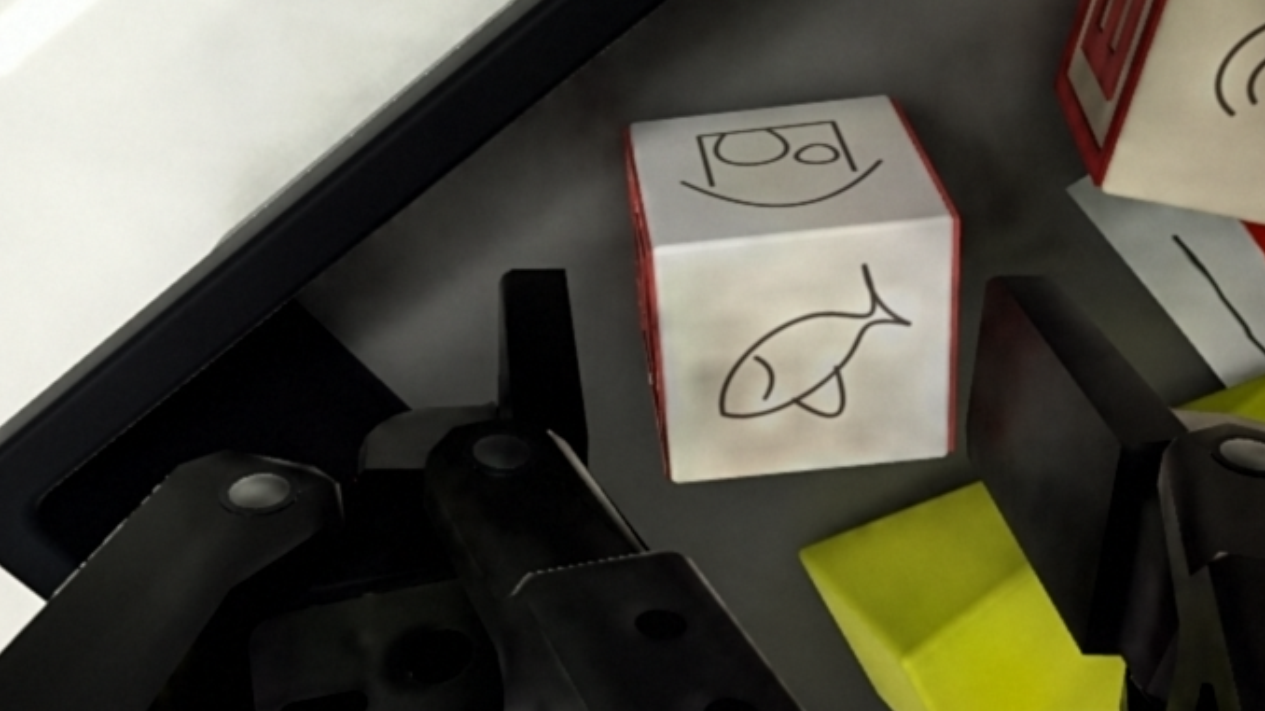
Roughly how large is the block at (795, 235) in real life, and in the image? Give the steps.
Real span ≈ 4.0 cm
Edges: (783, 106), (819, 468)
Span in the image = √((819 - 783)² + (468 - 106)²) = 364 px
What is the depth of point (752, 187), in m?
0.166
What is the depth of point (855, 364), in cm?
16.4
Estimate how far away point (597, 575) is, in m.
0.102
